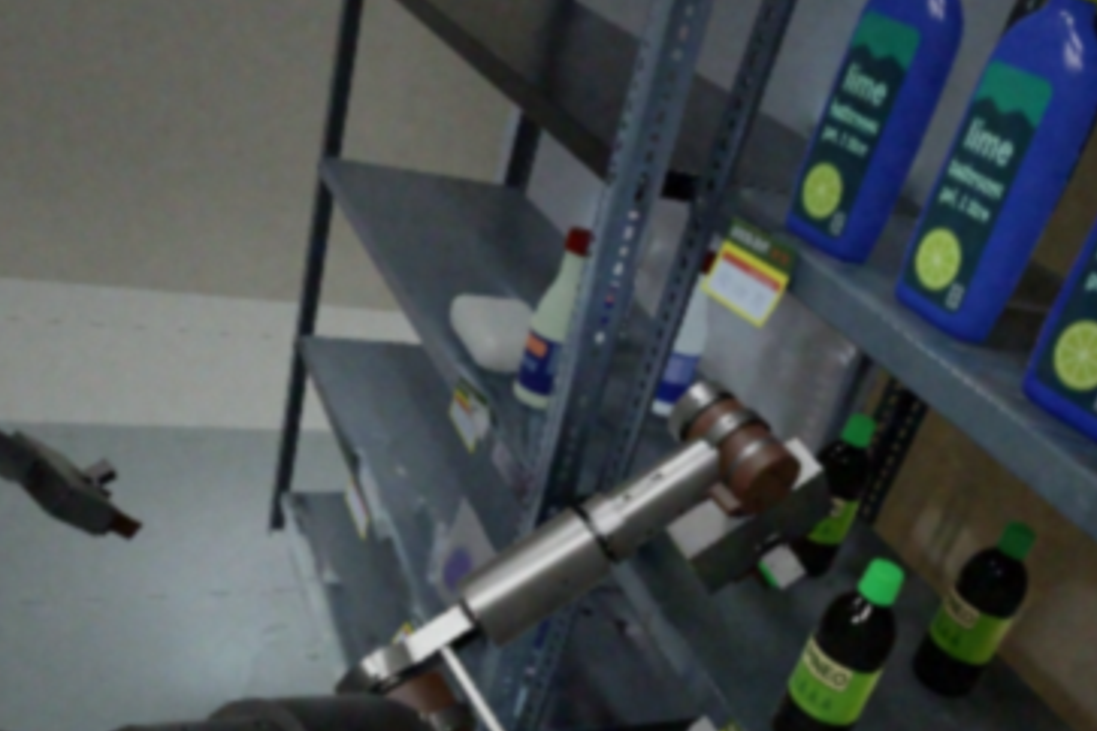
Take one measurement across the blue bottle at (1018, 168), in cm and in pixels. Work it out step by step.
Physical span ≈ 9.3 cm
Edge pixels: (951, 139), (1063, 187)
Span in pixels = √((1063 - 951)² + (187 - 139)²) = 122 px
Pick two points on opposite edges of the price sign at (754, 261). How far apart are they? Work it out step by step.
Physical span ≈ 6.7 cm
Edge pixels: (731, 307), (767, 236)
Span in pixels = √((767 - 731)² + (307 - 236)²) = 80 px
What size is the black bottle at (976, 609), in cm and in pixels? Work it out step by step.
Physical span ≈ 16.0 cm
Edge pixels: (933, 691), (1006, 555)
Span in pixels = √((1006 - 933)² + (691 - 555)²) = 154 px
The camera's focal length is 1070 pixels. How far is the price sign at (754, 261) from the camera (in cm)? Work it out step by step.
Distance from the camera = focal length × physical span / span in pixels = 1070 × 6.7 / 80 = 89.6 cm
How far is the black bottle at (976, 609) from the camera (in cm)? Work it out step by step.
Distance from the camera = focal length × physical span / span in pixels = 1070 × 16.0 / 154 = 111.2 cm
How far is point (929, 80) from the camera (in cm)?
81.7
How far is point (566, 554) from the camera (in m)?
0.749
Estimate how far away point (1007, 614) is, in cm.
103.1
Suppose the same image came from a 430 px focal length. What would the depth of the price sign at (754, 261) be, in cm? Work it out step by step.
Distance from the camera = focal length × physical span / span in pixels = 430 × 6.7 / 80 = 36.0 cm
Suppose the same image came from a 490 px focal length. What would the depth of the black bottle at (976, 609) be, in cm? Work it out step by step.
Distance from the camera = focal length × physical span / span in pixels = 490 × 16.0 / 154 = 50.9 cm
